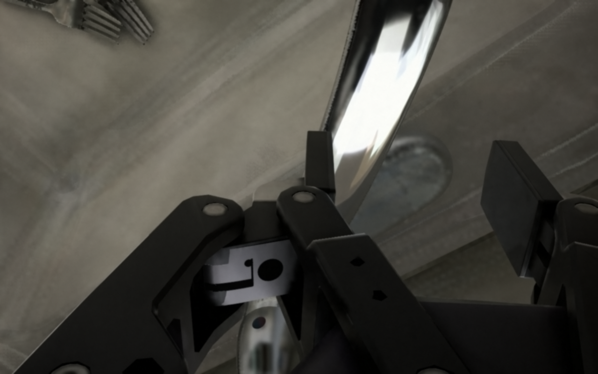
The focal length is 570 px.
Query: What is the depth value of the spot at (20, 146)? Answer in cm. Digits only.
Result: 57.5
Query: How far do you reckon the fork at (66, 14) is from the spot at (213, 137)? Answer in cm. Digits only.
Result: 17.7
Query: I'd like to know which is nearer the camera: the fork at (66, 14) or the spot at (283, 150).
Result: spot at (283, 150)
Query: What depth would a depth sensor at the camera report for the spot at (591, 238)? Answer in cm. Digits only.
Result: 11.1
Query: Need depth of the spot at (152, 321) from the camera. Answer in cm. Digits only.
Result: 8.7
